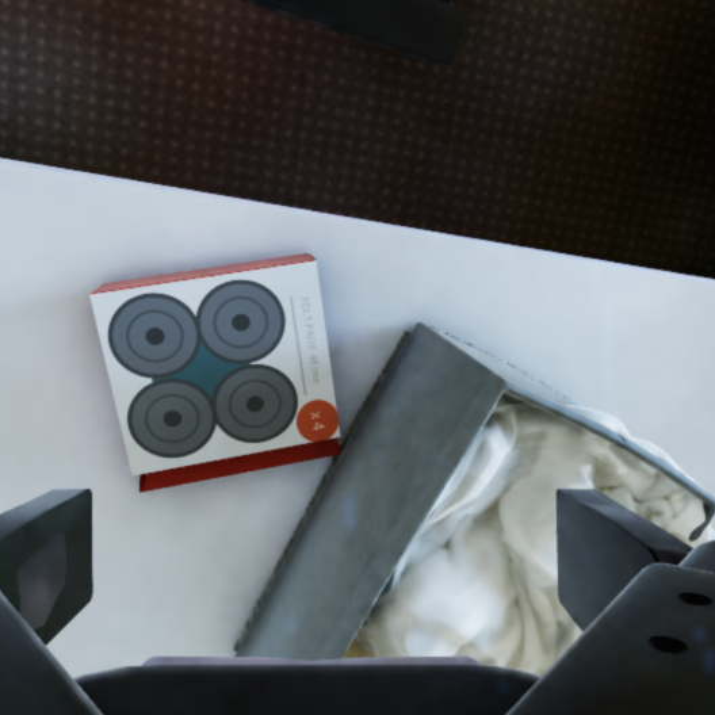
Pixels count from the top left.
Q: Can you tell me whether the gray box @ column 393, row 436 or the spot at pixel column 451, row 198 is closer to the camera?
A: the gray box @ column 393, row 436
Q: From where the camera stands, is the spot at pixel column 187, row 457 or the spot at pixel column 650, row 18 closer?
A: the spot at pixel column 187, row 457
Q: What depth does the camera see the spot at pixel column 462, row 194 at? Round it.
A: approximately 120 centimetres
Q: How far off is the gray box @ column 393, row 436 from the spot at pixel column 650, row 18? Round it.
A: approximately 120 centimetres
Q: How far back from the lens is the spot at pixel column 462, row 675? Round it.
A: approximately 5 centimetres
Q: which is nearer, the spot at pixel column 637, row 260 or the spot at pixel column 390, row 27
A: the spot at pixel column 390, row 27
